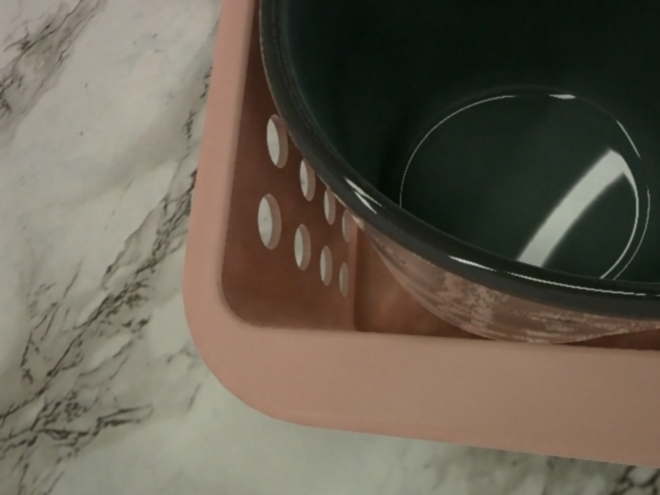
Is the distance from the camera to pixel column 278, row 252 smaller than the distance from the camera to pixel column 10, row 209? yes
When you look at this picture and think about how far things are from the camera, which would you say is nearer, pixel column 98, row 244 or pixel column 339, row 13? pixel column 339, row 13
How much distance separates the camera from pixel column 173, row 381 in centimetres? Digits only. 14.8
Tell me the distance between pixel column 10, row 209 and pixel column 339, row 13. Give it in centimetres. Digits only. 17.2
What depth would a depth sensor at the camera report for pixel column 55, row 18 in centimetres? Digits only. 21.3
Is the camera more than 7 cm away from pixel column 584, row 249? yes
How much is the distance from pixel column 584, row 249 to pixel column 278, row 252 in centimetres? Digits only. 8.9
